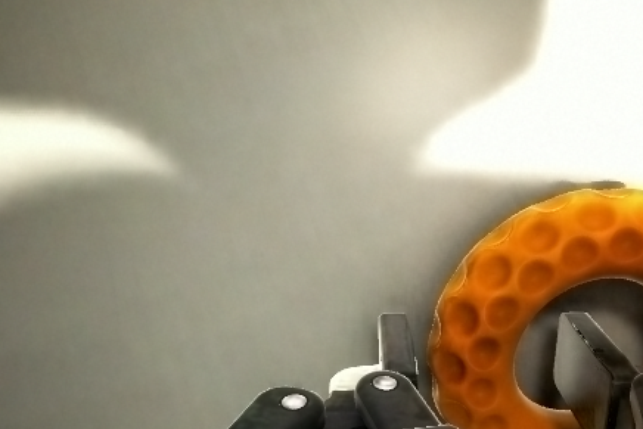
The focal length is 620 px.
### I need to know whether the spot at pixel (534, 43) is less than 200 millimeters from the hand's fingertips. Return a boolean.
True

